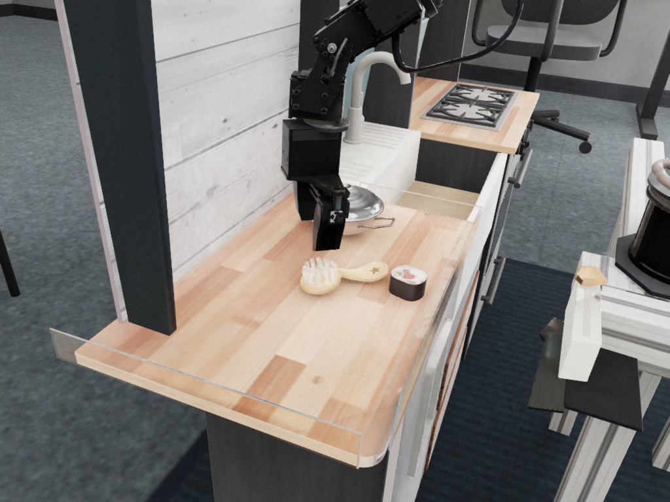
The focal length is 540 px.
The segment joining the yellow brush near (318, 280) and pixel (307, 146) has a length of 0.132 m.
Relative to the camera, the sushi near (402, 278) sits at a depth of 0.521 m.
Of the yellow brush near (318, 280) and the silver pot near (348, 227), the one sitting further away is the silver pot.
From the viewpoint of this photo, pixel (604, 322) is 0.460 m away.
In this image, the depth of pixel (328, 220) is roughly 0.459 m.
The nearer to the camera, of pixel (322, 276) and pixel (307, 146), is pixel (307, 146).
